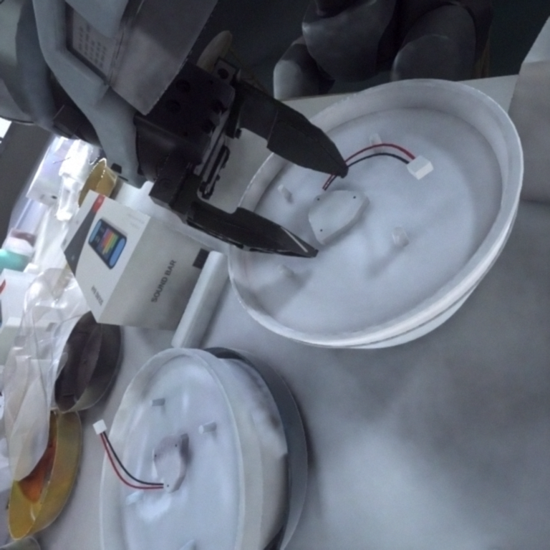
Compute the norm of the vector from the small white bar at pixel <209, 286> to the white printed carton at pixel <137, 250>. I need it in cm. Approx. 9.1 centimeters
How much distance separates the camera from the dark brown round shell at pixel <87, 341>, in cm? Approx. 48.4 centimeters
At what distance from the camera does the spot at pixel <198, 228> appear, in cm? Approx. 12.6 centimeters
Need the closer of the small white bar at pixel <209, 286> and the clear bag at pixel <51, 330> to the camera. The small white bar
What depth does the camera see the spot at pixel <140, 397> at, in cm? Approx. 22.8 centimeters
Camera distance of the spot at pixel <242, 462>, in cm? Approx. 13.0 centimeters
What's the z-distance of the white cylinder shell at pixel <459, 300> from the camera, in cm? Approx. 9.7 centimeters
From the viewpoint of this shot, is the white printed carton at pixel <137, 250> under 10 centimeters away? No
